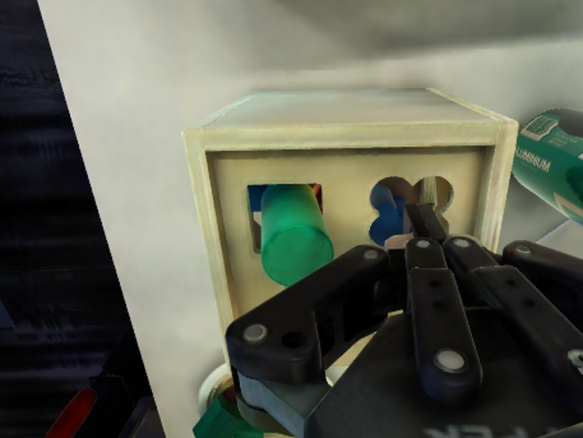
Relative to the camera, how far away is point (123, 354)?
62.2 centimetres

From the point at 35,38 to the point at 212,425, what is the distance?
1080mm

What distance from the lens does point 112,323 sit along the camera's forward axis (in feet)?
4.62

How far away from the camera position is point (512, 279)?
0.298 ft

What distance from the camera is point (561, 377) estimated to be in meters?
0.07

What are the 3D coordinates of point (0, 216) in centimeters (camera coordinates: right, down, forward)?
(-88.3, -0.8, 126.5)

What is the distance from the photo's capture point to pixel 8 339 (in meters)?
1.49

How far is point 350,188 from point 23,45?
1.19 meters

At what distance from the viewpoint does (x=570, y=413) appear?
63 mm

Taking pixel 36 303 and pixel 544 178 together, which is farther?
pixel 36 303

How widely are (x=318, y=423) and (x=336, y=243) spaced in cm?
11.8

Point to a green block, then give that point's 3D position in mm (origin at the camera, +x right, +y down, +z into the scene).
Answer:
(213, 433), at (-75, 213, 382)

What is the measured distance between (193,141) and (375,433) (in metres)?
0.13

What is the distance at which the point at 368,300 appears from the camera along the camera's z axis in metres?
0.12

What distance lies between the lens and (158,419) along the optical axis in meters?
1.60

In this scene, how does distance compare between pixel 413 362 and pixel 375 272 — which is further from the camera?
pixel 375 272

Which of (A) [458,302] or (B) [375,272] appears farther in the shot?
(B) [375,272]

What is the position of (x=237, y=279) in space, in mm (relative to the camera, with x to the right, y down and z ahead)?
(-27, 31, 198)
